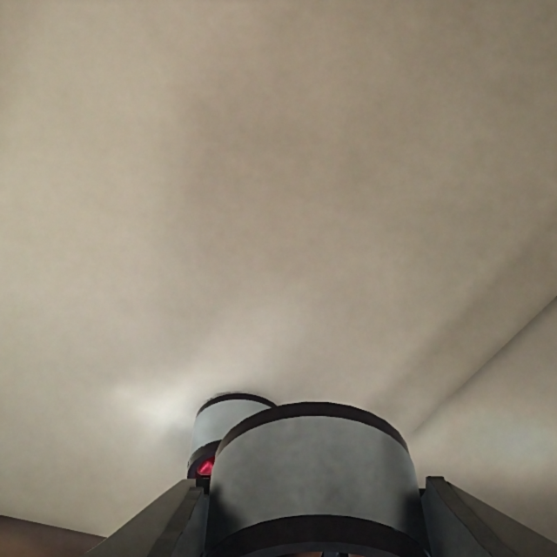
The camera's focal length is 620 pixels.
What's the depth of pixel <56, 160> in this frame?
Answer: That's 16.9 cm.
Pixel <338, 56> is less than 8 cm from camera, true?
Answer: no
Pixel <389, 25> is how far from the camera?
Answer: About 14.6 cm.
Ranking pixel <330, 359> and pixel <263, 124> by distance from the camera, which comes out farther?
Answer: Pixel <330, 359>, I'd say.
